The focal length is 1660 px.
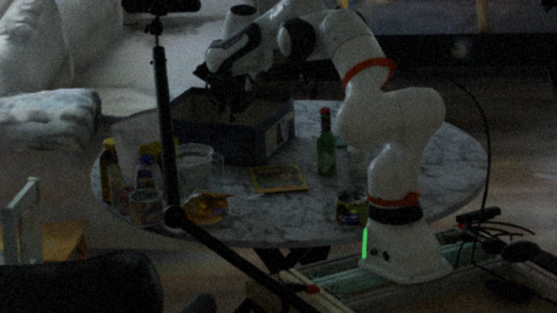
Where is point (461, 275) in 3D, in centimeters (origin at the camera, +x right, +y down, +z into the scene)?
(40.3, 26.2, 366.1)

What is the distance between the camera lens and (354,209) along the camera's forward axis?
3949mm

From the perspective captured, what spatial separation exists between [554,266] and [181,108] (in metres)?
1.29

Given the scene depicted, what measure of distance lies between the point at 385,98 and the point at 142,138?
763mm

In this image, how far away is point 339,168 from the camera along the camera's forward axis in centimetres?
434.0

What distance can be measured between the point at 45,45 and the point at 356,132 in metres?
2.58

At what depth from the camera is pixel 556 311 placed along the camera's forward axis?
355.8 cm

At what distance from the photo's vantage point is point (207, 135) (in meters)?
4.38

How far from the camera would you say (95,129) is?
5.32 m

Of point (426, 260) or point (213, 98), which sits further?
point (213, 98)

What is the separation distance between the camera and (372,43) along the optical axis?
3692 mm

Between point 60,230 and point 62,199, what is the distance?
17.7 centimetres

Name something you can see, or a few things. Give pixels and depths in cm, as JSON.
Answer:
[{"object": "orange snack bag", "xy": [211, 204], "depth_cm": 398.1}, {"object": "clear storage container", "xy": [134, 207], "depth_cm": 399.5}, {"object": "hedgehog book", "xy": [288, 183], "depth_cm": 422.3}, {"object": "green sauce bottle", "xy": [323, 163], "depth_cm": 427.5}]

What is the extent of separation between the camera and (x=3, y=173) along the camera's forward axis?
5.47m

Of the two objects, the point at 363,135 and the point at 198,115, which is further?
the point at 198,115

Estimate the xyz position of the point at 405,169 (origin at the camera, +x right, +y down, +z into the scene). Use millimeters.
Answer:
(277, 29, 3631)

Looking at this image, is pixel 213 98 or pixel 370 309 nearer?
pixel 370 309

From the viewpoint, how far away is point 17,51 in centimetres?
565.3
